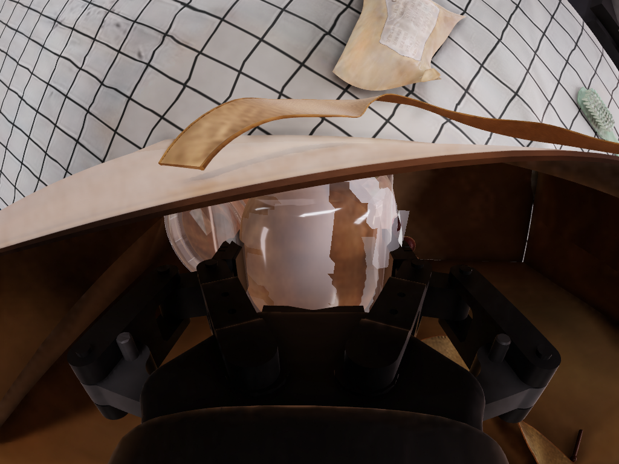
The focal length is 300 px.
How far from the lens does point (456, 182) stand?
0.28 meters

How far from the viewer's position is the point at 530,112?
247 mm

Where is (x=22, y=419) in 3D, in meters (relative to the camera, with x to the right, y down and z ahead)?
(-0.143, 0.094, 0.081)

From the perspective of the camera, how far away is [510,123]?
0.371 ft

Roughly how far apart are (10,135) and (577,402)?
640 millimetres

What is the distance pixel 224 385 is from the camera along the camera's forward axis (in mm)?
61

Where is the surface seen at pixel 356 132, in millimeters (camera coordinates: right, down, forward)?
(43, -92, 269)

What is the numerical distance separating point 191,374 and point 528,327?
3.68 inches

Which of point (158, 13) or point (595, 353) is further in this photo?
point (158, 13)

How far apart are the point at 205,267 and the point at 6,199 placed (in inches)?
17.56

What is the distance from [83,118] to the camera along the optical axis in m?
0.26

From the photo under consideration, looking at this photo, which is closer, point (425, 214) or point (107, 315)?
point (107, 315)

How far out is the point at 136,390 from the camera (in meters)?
0.06

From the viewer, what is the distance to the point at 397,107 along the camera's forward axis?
0.860 feet

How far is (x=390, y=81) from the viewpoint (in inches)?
9.22

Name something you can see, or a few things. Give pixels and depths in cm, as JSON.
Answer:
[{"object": "green brush", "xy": [589, 96], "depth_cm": 22.7}]

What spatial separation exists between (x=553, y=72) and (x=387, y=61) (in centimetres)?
22.6

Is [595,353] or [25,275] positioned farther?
[595,353]
